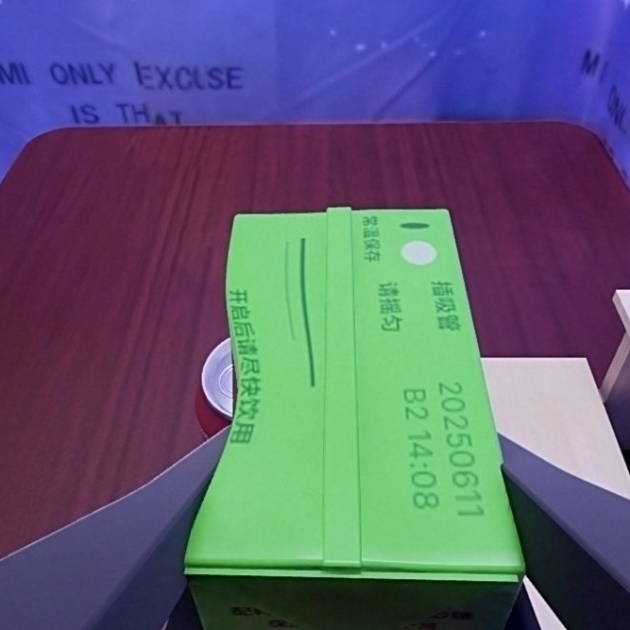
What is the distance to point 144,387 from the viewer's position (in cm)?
44.4

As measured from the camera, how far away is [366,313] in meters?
0.096

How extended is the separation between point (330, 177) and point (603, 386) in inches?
13.24

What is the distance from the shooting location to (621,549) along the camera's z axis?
0.054 meters

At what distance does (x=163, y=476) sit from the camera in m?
0.082

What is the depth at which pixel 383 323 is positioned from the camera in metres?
0.094

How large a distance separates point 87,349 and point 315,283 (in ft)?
1.322

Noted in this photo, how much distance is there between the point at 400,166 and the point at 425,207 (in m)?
0.069

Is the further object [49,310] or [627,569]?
[49,310]

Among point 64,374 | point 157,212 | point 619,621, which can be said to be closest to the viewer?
point 619,621

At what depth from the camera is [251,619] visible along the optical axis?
3.28 inches

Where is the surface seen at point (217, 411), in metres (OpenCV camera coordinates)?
(-0.044, 0.043, 0.293)

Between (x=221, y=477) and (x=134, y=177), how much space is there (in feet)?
1.917

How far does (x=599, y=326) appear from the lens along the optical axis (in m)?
0.472

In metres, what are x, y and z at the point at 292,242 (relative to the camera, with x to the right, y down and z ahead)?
(-0.004, -0.013, 0.110)

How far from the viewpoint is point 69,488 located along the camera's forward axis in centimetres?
39.5

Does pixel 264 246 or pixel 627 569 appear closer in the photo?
pixel 627 569
